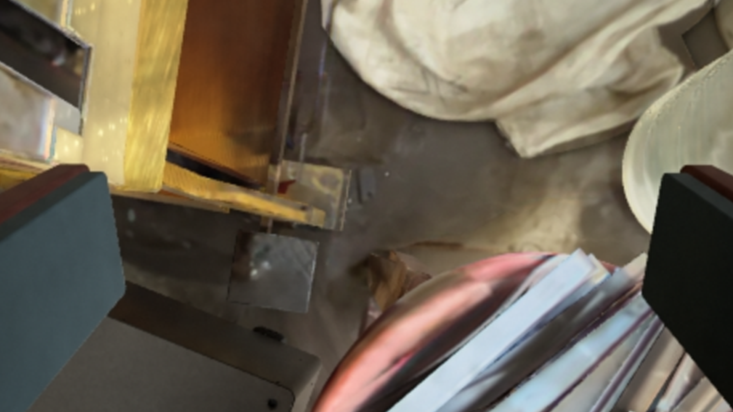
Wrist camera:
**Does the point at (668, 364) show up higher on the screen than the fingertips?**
No

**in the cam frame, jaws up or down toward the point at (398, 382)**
Down

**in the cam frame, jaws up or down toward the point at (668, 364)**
Down

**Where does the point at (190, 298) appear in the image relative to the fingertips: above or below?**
Below

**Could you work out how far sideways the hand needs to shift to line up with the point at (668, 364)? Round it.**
19 cm right

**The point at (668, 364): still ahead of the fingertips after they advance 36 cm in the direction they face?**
No

